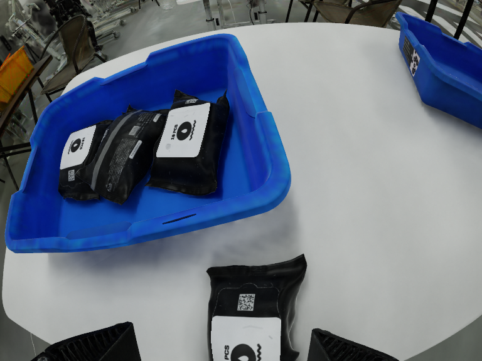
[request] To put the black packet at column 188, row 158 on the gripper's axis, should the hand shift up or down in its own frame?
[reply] Up
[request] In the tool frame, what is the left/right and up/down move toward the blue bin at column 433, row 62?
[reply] Right 26.6 centimeters / up 24.4 centimeters
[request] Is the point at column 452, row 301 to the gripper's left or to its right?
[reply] Right
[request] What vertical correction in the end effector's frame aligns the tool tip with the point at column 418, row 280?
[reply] Down 1.5 centimeters
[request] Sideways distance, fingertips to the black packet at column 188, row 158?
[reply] Left 4.3 centimeters
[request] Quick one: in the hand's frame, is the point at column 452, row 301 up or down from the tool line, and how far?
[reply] Down 4.6 centimeters
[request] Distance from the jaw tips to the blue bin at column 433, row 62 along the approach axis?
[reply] 7.3 centimeters
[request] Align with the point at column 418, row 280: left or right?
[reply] Right
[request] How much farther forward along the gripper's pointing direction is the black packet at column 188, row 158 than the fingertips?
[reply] 11.4 centimeters
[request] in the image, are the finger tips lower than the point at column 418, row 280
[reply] Yes
